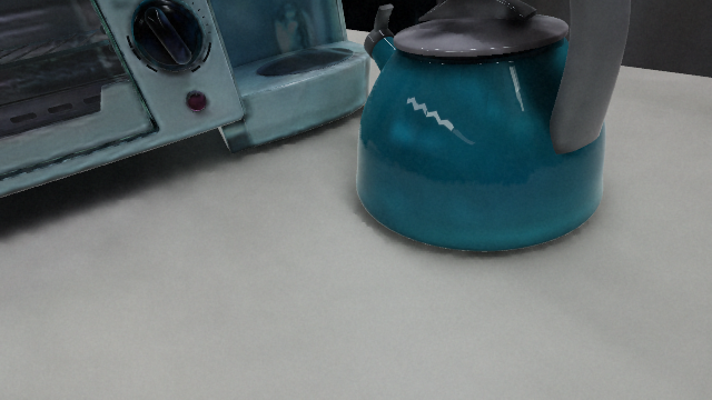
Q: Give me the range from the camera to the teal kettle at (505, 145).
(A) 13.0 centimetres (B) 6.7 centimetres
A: A
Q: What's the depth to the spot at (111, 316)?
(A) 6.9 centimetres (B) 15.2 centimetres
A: B
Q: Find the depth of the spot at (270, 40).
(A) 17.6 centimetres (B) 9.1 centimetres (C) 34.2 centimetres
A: C
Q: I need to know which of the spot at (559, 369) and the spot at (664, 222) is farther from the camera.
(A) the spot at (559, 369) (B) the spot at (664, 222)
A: B
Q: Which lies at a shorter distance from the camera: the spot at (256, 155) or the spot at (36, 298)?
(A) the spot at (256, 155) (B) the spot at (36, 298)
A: B
